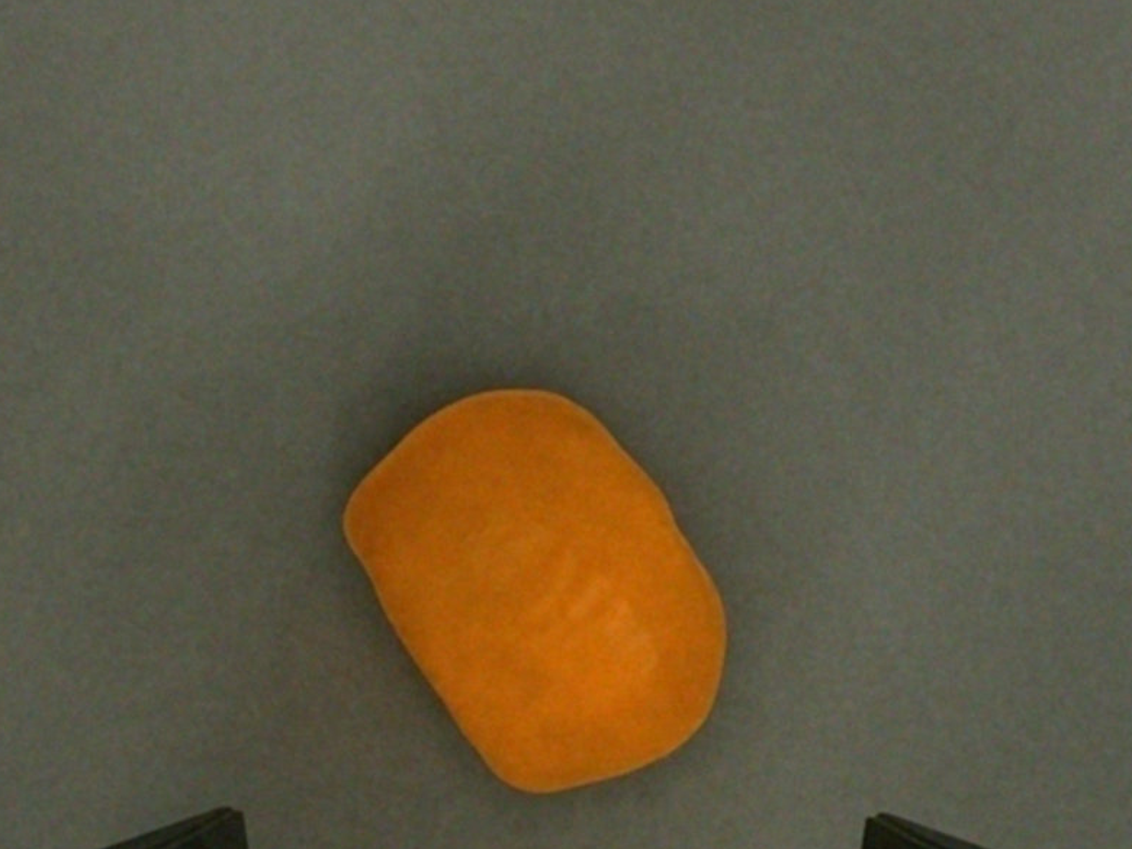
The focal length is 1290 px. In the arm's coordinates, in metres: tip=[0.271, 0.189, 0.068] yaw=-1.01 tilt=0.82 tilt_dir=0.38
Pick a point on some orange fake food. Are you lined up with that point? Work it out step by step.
Orange fake food: pixel (526, 640)
Going straight down, the gripper lands at: (415, 786)
Error right in the picture ~ 0.013 m
Error up in the picture ~ 0.028 m
Picture right, in the arm's axes = (cos(yaw), sin(yaw)) = (cos(-1.01), sin(-1.01)) = (0.532, -0.847)
Picture up, in the arm's axes = (-sin(yaw), cos(yaw)) = (0.847, 0.532)
Move = error right * picture right + error up * picture up = 0.013 * (0.532, -0.847) + 0.028 * (0.847, 0.532) = (0.031, 0.004) m
New position = tip + move = (0.271, 0.189) + (0.031, 0.004) = (0.302, 0.193) m
Length of the move = sqrt(0.031**2 + 0.004**2) = 0.031 m
Lined up (within 0.02 m)? 0.031 >= 0.02, so no
